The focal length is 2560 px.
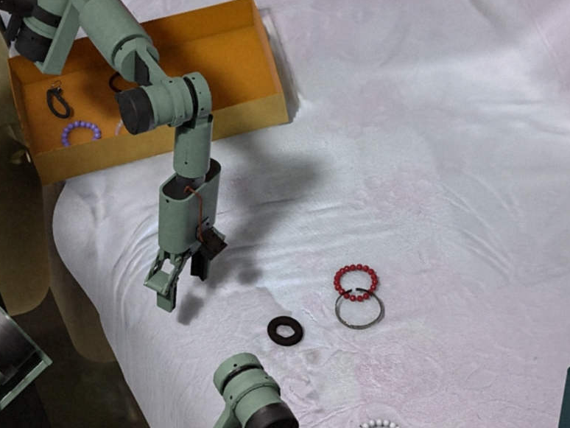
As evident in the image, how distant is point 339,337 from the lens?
3385 mm

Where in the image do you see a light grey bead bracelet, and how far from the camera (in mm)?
(386, 423), 3286 mm

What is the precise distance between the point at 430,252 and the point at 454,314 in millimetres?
111

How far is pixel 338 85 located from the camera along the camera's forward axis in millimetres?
3697

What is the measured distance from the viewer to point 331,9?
12.521ft

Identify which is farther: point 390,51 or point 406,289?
point 390,51

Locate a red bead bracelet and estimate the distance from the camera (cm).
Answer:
(338, 276), 344.3 cm

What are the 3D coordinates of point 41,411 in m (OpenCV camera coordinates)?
(-0.321, 0.260, 3.378)

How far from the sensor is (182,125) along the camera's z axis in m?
3.188

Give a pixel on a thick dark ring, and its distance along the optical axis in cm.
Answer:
(272, 328), 338.3 cm

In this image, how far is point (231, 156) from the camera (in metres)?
3.600

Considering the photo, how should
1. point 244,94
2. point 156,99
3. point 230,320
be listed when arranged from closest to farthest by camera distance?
1. point 156,99
2. point 230,320
3. point 244,94

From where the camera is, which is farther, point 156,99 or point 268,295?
point 268,295

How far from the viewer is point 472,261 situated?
347.1cm

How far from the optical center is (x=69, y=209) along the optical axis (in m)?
3.585

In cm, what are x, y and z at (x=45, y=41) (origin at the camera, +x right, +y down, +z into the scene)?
(-31.7, -22.8, 337.5)

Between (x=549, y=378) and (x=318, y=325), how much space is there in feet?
1.024

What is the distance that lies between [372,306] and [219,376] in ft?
2.117

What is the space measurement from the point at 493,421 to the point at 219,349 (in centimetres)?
37.7

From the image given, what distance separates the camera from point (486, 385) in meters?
3.340
